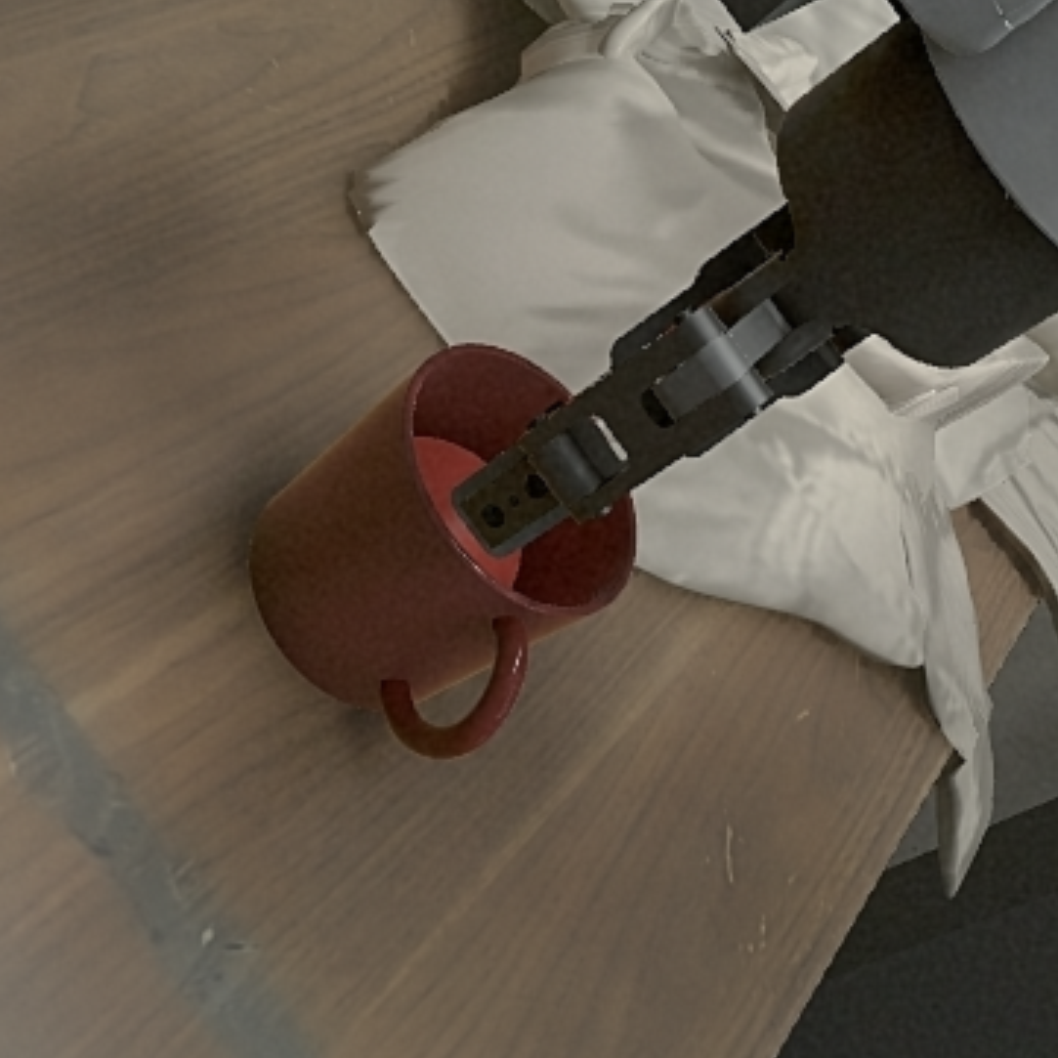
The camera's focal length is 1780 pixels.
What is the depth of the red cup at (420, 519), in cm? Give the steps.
True size ≈ 7.9 cm
Endpoints: (340, 438), (541, 640)
Size in the image = √((541 - 340)² + (640 - 438)²) = 285 px
Depth = focal length × true size / size in the image = 1780 × 7.9 / 285 = 49.3 cm
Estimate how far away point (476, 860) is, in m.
0.52
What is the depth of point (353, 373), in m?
0.59
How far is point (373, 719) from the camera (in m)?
0.52
